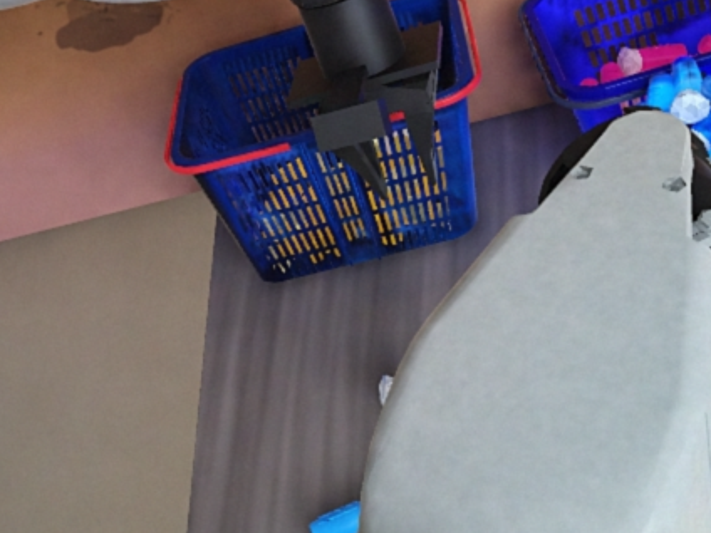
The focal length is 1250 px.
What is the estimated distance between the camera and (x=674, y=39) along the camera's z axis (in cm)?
108.1

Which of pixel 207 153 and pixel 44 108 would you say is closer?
pixel 207 153

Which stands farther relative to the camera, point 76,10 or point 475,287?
point 76,10

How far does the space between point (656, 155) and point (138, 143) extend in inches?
32.63

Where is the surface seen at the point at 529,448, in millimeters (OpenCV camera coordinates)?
(47, 50, 353)

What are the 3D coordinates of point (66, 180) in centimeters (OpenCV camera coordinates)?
(-28.5, -8.5, 121.0)

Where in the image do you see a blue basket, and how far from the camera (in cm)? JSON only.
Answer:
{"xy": [217, 144], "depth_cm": 109.3}

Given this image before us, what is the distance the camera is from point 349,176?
99.2cm

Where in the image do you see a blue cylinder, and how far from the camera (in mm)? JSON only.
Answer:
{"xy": [691, 113], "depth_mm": 877}

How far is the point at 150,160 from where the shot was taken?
1.195 metres

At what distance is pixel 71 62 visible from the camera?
1.126 m

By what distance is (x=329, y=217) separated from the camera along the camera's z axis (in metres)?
1.022

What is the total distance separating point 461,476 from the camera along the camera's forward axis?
0.353 m

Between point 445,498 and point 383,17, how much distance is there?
49.2 centimetres

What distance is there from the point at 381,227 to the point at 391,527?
2.338 feet

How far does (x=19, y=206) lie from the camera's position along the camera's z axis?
123.0 cm

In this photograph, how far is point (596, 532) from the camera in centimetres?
33.4

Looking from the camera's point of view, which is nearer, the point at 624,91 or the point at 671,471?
the point at 671,471

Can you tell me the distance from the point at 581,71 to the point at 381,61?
13.63 inches
